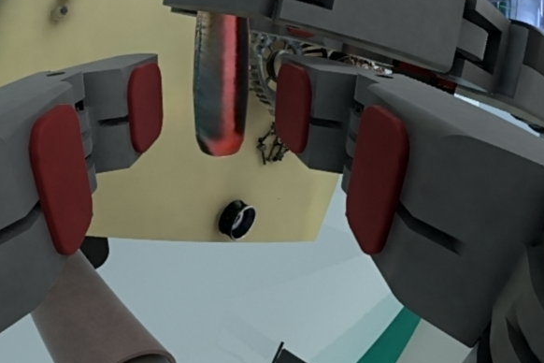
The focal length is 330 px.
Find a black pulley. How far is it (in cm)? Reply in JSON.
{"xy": [242, 218], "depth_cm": 52.5}
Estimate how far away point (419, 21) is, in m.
0.102
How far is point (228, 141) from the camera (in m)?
0.165
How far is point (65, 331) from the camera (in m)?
0.378
